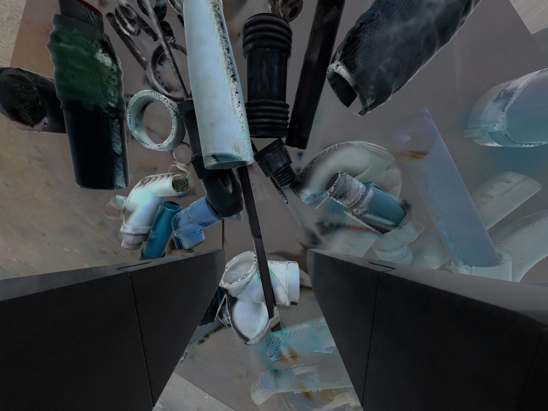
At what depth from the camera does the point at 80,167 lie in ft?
0.471

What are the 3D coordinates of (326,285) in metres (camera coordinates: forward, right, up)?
(0.062, 0.019, -0.029)

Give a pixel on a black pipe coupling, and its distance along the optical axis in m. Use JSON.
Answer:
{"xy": [269, 47], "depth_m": 0.115}

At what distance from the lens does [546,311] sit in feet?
0.058

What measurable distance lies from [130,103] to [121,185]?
0.075 m

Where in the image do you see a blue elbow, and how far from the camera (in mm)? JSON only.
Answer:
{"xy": [197, 211], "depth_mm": 158}

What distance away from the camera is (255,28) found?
11.0cm

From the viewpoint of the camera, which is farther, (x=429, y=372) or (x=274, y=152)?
(x=274, y=152)

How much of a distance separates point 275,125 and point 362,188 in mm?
77

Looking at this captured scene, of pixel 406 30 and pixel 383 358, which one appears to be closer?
pixel 383 358

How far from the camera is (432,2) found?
3.76 inches

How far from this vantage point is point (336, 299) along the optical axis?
54 millimetres

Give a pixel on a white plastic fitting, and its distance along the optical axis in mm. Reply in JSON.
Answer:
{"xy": [135, 224], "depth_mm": 169}

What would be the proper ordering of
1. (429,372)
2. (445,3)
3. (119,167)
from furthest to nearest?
(119,167) → (445,3) → (429,372)

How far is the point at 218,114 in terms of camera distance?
0.357 ft

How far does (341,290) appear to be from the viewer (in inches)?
2.02

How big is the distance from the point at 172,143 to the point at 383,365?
188 mm

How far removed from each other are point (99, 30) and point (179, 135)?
8.2 cm

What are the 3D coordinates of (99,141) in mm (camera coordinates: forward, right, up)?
(141, -145, 53)

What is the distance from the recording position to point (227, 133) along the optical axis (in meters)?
0.111

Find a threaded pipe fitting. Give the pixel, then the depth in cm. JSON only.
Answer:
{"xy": [358, 204], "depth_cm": 11.6}
